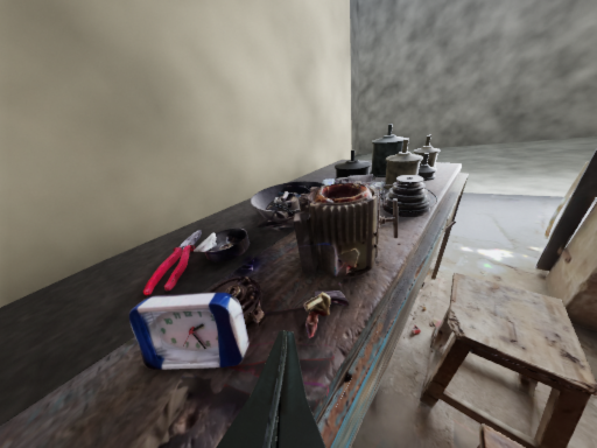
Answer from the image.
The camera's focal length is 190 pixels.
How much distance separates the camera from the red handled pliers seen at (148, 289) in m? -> The camera is 0.337 m from the red handled pliers seen at (148, 289).
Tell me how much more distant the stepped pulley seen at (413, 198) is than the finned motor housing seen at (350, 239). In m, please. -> Roughly 0.173 m farther from the camera.
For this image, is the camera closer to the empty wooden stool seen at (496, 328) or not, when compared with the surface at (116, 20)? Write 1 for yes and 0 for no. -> 0
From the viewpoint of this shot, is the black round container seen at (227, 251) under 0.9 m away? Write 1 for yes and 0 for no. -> 1
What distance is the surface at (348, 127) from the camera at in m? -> That's 1.367 m.
